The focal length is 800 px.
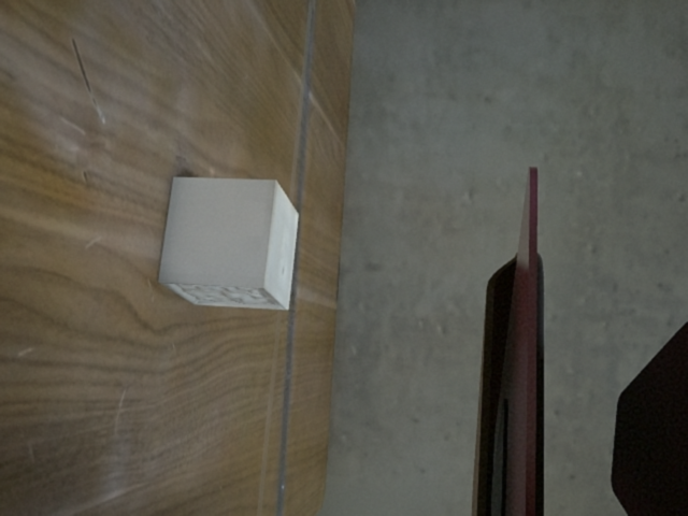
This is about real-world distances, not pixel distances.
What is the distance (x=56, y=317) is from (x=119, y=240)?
0.058 metres

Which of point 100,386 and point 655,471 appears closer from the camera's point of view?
point 655,471

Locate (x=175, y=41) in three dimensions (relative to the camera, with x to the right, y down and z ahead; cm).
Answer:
(-8.2, -10.6, 39.1)

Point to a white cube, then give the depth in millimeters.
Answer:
[223,260], 377 millimeters

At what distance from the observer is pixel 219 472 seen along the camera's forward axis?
49.1 cm

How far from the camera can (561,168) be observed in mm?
871

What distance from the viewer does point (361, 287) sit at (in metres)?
0.885

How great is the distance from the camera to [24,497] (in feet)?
0.901

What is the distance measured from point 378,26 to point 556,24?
198 millimetres

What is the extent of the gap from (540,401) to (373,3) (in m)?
0.890

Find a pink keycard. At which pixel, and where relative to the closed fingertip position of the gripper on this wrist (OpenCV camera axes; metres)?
(521, 367), offset (0.023, -0.010, -0.015)

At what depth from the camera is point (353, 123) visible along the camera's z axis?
909 mm

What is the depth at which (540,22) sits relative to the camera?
0.893 meters

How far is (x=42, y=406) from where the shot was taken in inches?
11.17

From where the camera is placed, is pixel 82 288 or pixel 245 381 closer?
pixel 82 288

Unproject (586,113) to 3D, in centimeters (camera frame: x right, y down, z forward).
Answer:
(26.5, -15.8, 87.4)

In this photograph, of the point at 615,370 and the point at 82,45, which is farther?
the point at 615,370

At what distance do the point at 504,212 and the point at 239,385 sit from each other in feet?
1.466

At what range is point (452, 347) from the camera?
0.864m
